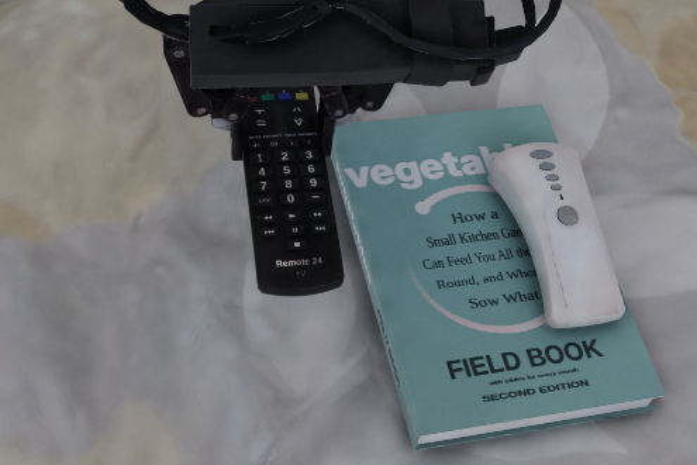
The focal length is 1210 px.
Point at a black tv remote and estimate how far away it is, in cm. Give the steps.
Position in the image: (303, 199)
Endpoints: (246, 196), (329, 186)
Span in the image = √((329 − 246)² + (196 − 186)²) = 84 px
True span ≈ 4.9 cm
Depth = focal length × true span ÷ span in the image = 1210 × 4.9 ÷ 84 = 70.6 cm
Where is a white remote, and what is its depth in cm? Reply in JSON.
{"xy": [539, 203], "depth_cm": 78.5}
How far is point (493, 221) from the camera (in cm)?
81.1
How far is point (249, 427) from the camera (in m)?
0.722
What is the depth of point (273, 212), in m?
0.700
